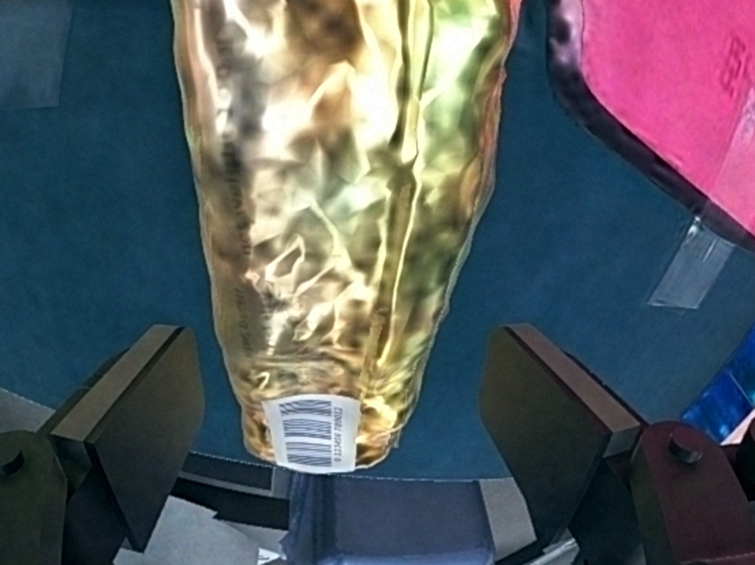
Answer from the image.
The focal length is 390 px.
[request] Determine the left-right offset of the point at (290, 351) from the fingertips. Report lengths in cm.
[reply] Left 1.0 centimeters.
[request] Sideways distance, fingertips to the point at (27, 160) (cm)?
[reply] Left 10.4 centimeters.
[request] Please report the distance between the lens and the point at (290, 351). Report lengths in cm.
[reply] 7.5 centimeters.
[request] Which direction along the image's vertical axis must the gripper shift to point at the point at (27, 160)?
[reply] Up.
